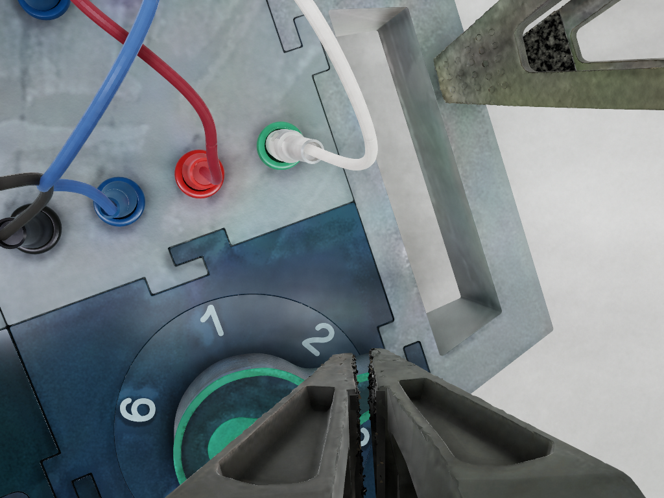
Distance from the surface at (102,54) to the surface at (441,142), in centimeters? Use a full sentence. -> The surface at (441,142) and the surface at (102,54) sit about 10.0 centimeters from each other.
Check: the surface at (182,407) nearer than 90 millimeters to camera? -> no
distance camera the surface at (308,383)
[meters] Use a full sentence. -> Looking through the camera, the surface at (308,383) is about 0.123 meters away.
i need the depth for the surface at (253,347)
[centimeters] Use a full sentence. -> The surface at (253,347) lies at roughly 20.9 centimeters from the camera.
